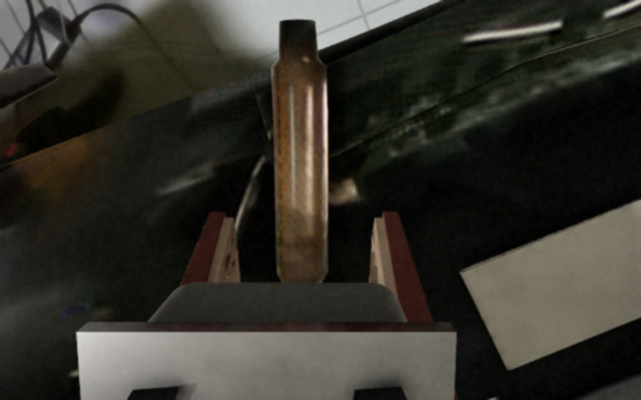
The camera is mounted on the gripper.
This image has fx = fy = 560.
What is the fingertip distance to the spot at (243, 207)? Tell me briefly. From the fingertips, the distance to the spot at (243, 207) comes to 3.0 centimeters.
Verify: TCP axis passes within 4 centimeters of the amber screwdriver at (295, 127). yes
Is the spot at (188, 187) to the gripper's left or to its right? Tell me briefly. Relative to the end effector, the spot at (188, 187) falls on the left.
